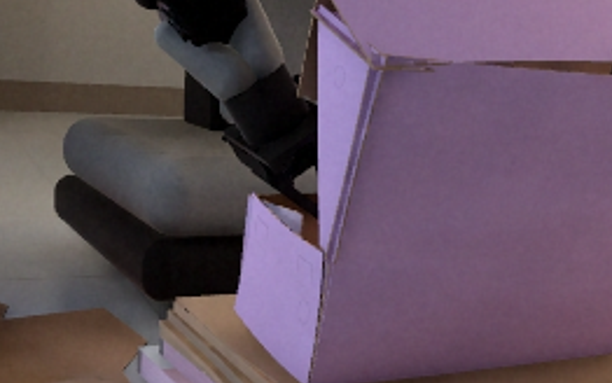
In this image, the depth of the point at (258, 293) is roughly 31.3 inches.
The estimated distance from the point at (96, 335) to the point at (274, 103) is 16.7 inches.
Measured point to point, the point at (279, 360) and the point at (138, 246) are 14.8 inches apart.
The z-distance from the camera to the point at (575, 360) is 31.8 inches.
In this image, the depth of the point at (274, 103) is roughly 30.3 inches.
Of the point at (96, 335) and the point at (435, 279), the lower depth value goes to the point at (435, 279).
